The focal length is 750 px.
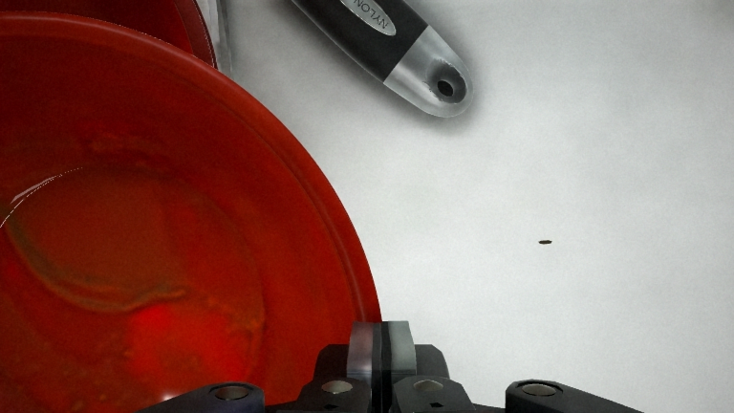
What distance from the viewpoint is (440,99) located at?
0.292 meters

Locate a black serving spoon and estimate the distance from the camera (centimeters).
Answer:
(403,35), 28.4 centimeters

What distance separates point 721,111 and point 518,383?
0.222m

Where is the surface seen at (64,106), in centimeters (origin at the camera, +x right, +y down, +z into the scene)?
(-8.2, -2.7, 20.5)

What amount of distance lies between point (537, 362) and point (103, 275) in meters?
0.188

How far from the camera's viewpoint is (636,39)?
0.991 ft

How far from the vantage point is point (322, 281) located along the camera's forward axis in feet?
0.653

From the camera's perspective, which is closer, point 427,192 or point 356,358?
point 356,358

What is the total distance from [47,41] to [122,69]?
0.058 feet

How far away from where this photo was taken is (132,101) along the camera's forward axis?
0.200 meters

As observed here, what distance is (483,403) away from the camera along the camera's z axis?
32.9 centimetres

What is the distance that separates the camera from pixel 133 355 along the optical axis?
23.0 centimetres

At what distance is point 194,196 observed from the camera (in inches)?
8.77

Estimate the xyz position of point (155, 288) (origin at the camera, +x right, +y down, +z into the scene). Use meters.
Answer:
(-0.064, 0.025, 0.227)

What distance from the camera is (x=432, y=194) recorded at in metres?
0.316

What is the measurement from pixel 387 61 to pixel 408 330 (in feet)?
0.475

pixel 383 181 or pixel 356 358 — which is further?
pixel 383 181

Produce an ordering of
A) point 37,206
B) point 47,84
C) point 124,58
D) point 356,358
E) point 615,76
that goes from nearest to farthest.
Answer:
point 356,358 → point 124,58 → point 47,84 → point 37,206 → point 615,76
